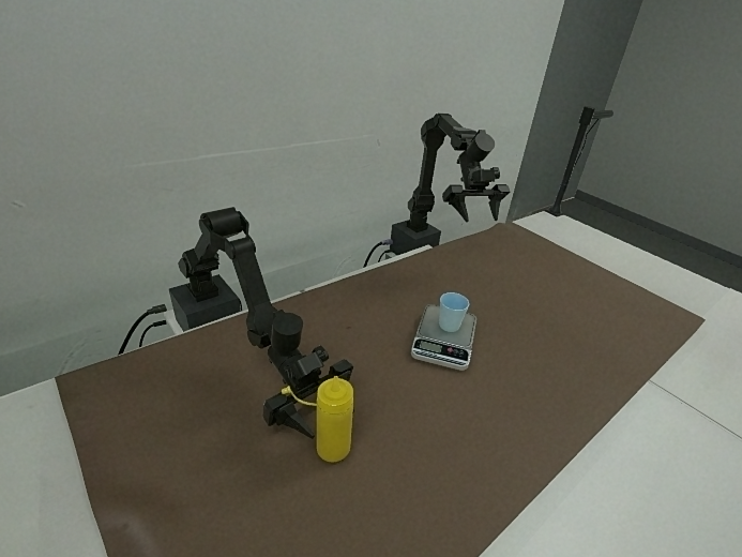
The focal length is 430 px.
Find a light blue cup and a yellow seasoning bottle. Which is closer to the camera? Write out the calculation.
Light blue cup: at (448, 301), depth ≈ 114.5 cm
Yellow seasoning bottle: at (327, 448), depth ≈ 79.1 cm
Compare the depths: 79.1 < 114.5
Closer to the camera: yellow seasoning bottle
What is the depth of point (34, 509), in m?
0.693
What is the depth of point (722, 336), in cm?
134.6
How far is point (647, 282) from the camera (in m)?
1.589
